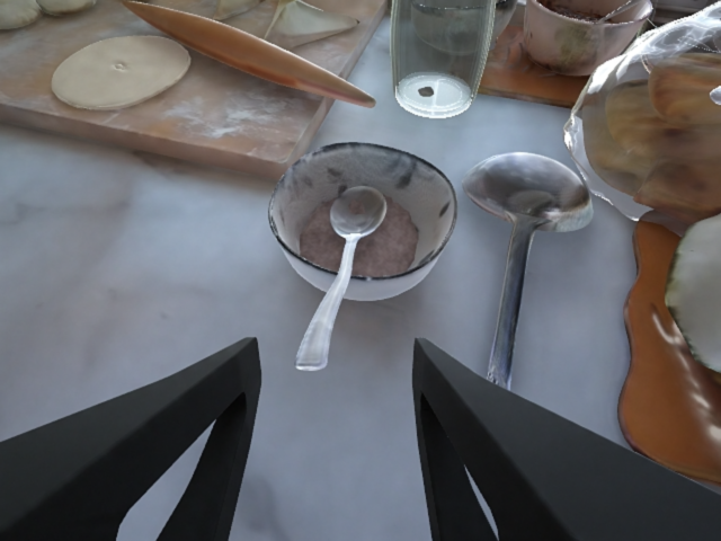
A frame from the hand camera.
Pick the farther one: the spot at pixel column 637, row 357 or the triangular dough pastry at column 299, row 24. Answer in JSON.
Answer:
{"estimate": "triangular dough pastry at column 299, row 24"}
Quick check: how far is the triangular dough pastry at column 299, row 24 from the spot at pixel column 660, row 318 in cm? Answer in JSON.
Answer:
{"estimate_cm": 41.1}
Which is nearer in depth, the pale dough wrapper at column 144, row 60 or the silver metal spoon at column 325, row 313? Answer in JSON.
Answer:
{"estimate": "silver metal spoon"}
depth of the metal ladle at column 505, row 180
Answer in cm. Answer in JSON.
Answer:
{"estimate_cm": 29.7}
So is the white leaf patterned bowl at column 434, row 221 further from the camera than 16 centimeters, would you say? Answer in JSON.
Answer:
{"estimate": true}
